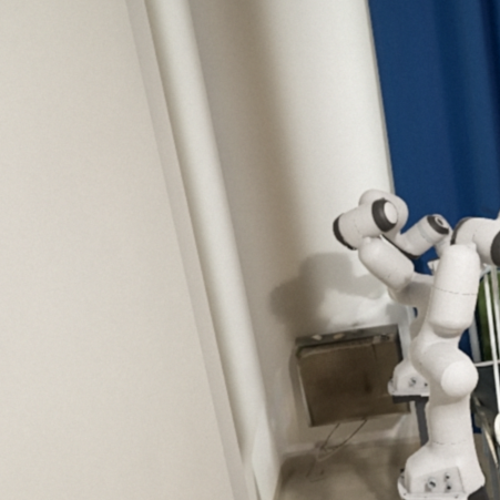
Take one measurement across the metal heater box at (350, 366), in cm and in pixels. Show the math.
True size ≈ 39.8 cm
Edges: (345, 330), (358, 421)
Apparent size = sqrt((358 - 345)^2 + (421 - 330)^2) = 92 px
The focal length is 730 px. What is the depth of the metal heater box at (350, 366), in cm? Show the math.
Distance from the camera = focal length * true size / apparent size = 730 * 39.8 / 92 = 315.8 cm
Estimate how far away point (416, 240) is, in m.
2.545
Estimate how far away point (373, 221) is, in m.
2.186
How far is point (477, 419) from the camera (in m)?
2.763
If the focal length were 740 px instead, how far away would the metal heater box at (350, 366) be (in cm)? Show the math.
Distance from the camera = focal length * true size / apparent size = 740 * 39.8 / 92 = 320.1 cm
